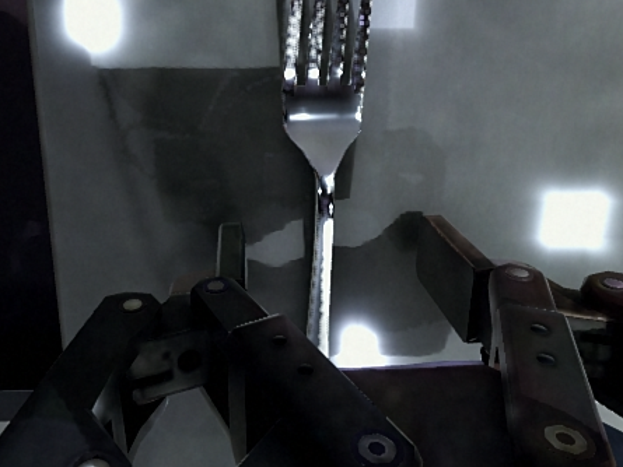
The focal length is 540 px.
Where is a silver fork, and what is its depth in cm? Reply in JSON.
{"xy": [317, 108], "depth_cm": 16.4}
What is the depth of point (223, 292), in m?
0.120
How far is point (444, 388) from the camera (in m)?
0.094
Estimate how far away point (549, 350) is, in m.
0.091
